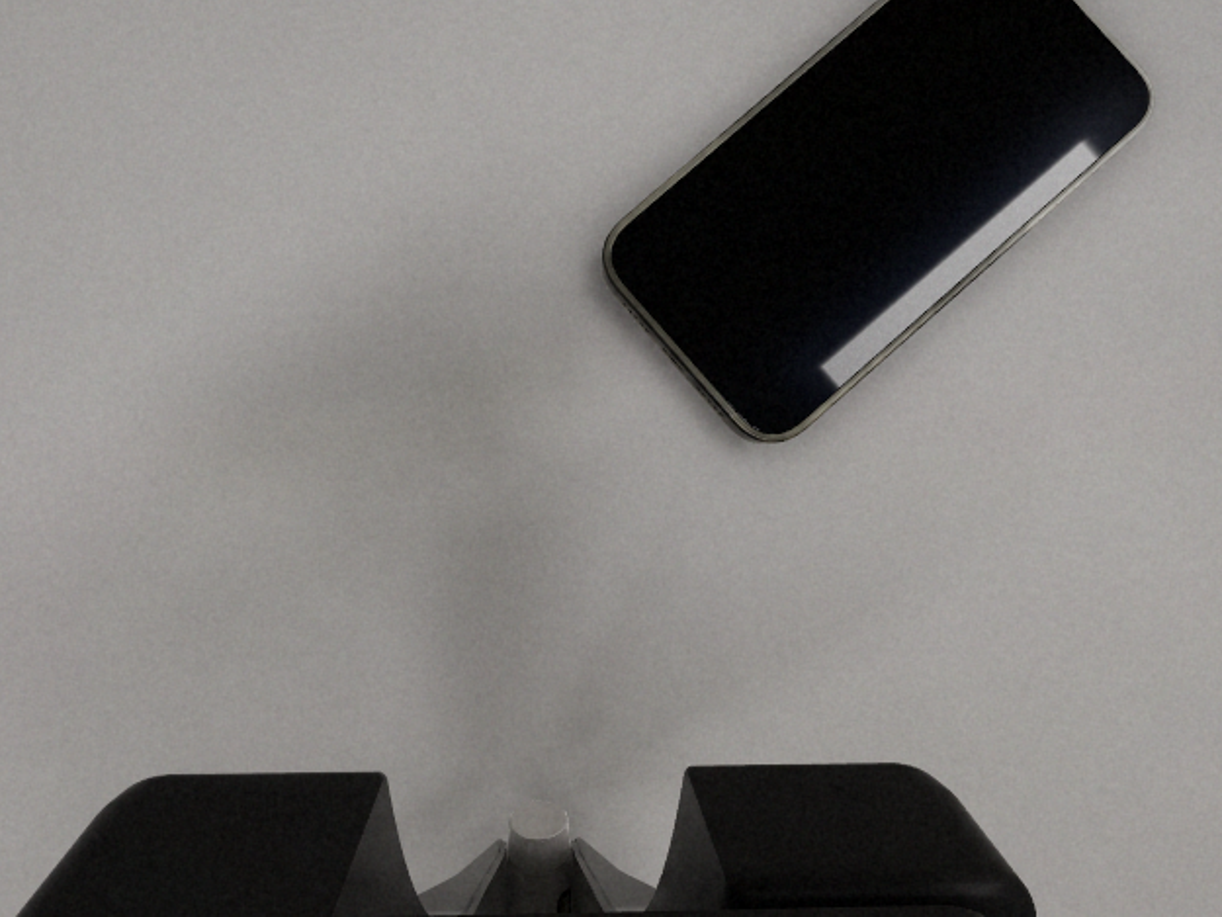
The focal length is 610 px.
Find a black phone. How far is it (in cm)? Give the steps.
Pixel: (861, 231)
Edge pixels: (786, 78), (969, 285)
Apparent size = √((969 − 786)² + (285 − 78)²) = 276 px
Real size ≈ 7.4 cm
Depth = focal length × real size ÷ apparent size = 610 × 7.4 ÷ 276 = 16.4 cm
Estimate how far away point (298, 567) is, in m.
0.165
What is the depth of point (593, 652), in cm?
16.5
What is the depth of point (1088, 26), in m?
0.166
